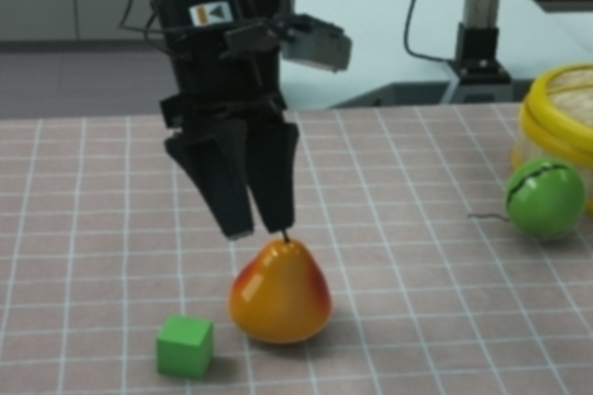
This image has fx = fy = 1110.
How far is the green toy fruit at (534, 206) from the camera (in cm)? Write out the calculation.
Physical size ≈ 7.0 cm
Endpoints: (509, 179), (561, 235)
Size in the image = √((561 − 509)² + (235 − 179)²) = 76 px
Distance = focal length × physical size ÷ size in the image = 1110 × 7.0 ÷ 76 = 102.2 cm
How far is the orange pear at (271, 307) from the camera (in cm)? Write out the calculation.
Physical size ≈ 7.7 cm
Endpoints: (245, 334), (316, 263)
Size in the image = √((316 − 245)² + (334 − 263)²) = 100 px
Distance = focal length × physical size ÷ size in the image = 1110 × 7.7 ÷ 100 = 85.5 cm
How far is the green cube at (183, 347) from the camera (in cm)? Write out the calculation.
Physical size ≈ 4.5 cm
Endpoints: (179, 378), (189, 317)
Size in the image = √((189 − 179)² + (378 − 317)²) = 62 px
Distance = focal length × physical size ÷ size in the image = 1110 × 4.5 ÷ 62 = 80.6 cm
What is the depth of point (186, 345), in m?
0.812
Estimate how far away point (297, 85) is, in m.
1.354
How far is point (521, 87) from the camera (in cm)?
142.5
